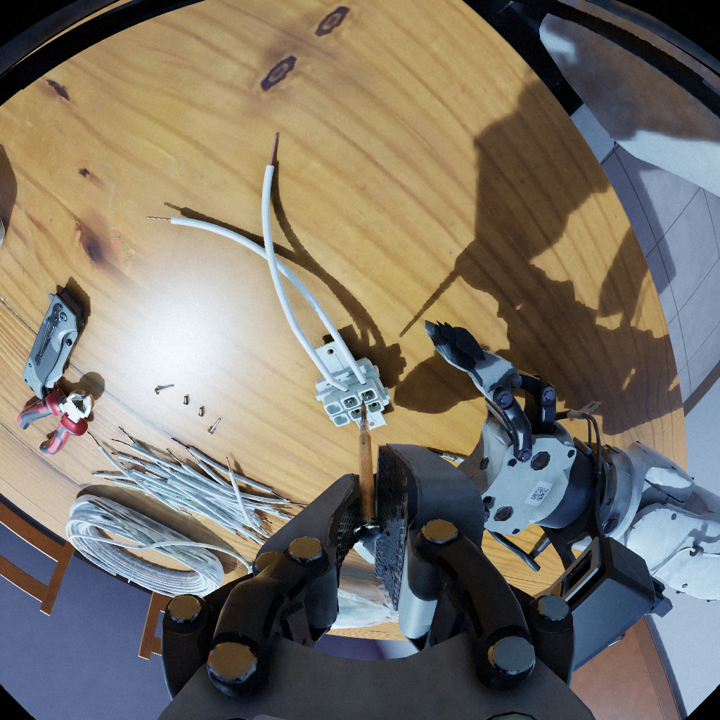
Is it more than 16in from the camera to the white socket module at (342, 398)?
No
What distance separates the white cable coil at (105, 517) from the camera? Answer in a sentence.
The range from the camera to the white cable coil at (105, 517) is 26.9cm.
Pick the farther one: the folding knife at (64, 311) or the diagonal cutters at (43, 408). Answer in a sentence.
Of the folding knife at (64, 311) and the diagonal cutters at (43, 408), the more remote from the camera is the diagonal cutters.
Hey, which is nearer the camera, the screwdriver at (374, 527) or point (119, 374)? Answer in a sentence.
Comparing the screwdriver at (374, 527) and point (119, 374), the smaller distance from the camera belongs to the screwdriver at (374, 527).
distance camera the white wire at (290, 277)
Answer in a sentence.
In camera coordinates, the white wire at (290, 277) has a depth of 17.8cm.
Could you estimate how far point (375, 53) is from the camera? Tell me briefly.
In camera coordinates, point (375, 53) has a depth of 12.4cm.
